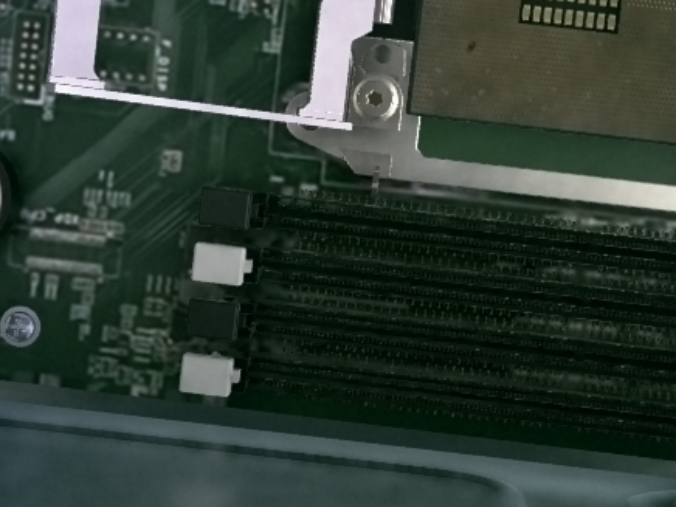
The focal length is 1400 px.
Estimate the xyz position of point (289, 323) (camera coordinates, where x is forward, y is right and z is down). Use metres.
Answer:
(0.272, -0.009, 0.013)

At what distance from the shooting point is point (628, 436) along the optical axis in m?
0.271

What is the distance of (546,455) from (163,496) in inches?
3.52

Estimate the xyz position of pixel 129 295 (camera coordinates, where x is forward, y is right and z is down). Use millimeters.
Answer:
(275, -41, 8)

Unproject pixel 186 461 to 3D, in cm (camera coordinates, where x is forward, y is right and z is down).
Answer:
(25.4, -2.7, 3.7)

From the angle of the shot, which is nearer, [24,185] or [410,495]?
[410,495]

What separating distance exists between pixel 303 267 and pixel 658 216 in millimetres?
69

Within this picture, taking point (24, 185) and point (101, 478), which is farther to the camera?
point (24, 185)

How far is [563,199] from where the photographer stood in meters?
0.269

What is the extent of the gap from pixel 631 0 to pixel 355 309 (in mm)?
79

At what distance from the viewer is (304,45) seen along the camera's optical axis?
0.270m

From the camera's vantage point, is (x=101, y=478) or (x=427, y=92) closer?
(x=101, y=478)

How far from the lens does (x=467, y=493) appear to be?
0.252 metres

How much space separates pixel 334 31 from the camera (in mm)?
257

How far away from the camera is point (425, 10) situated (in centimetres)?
26.5

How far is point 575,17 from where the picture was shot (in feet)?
0.871

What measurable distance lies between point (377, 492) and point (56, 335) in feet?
0.241

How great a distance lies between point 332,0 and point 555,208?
0.059 meters

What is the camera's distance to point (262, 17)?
27.0 cm

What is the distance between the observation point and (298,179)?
10.70 inches

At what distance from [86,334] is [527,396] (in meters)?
0.087
